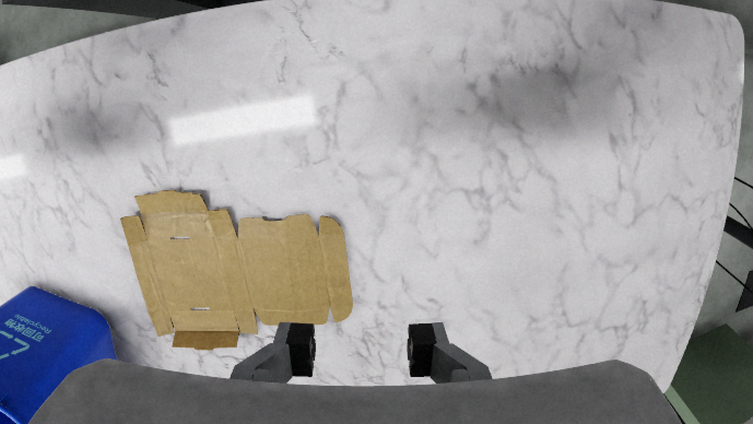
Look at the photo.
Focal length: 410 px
Up or down from the gripper's aim in the wrist cam: how far to the spot at 396,120? Round it. up 5 cm
distance camera the brown flattened cardboard seen at 181,269
Round it. 48 cm
On which side, left or right, of the fingers is the brown flattened cardboard seen at 181,269? left
Align with the spot at 199,12: left or right? left
gap between jaw tips and the spot at 326,255? Round it. 31 cm
